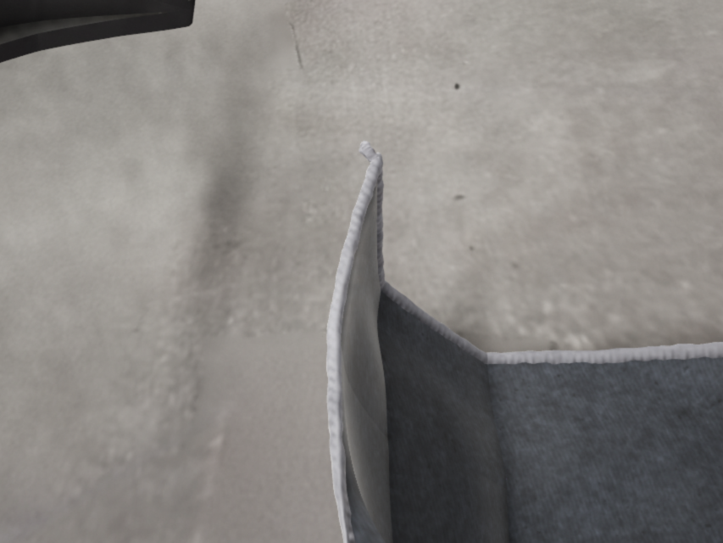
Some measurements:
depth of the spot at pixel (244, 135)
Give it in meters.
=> 0.346 m
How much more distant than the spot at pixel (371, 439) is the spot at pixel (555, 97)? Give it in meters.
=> 0.163 m
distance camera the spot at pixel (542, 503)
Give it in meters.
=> 0.236 m
